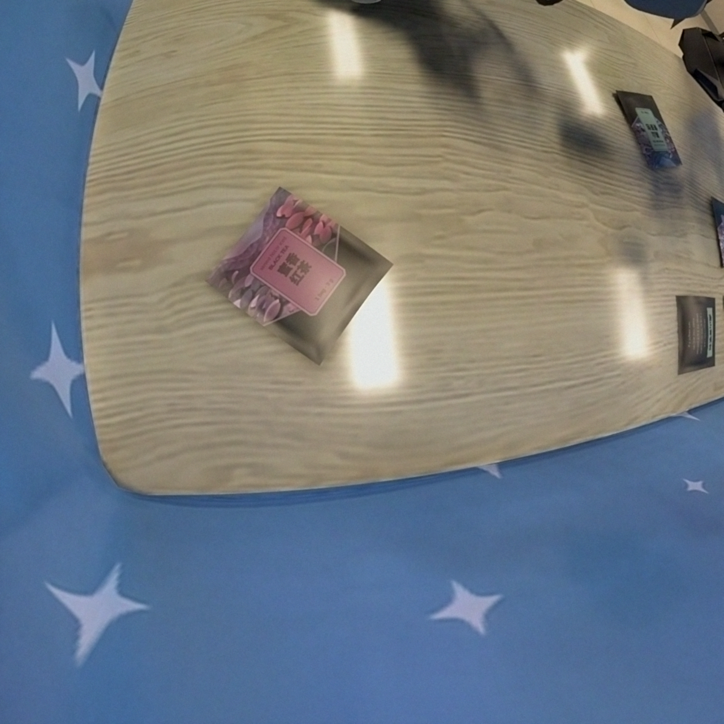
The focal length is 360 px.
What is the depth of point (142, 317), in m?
0.210
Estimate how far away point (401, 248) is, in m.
0.226
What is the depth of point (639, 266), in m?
0.250
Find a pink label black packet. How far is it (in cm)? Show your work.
Position in the image: (297, 251)
Edges: (261, 324), (335, 222)
Span in the image = sqrt((335 - 261)**2 + (324 - 222)**2) = 126 px
True span ~ 7.9 cm
Depth = focal length * true span / span in the image = 360 * 7.9 / 126 = 22.6 cm
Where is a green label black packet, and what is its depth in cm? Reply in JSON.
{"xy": [647, 126], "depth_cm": 23.8}
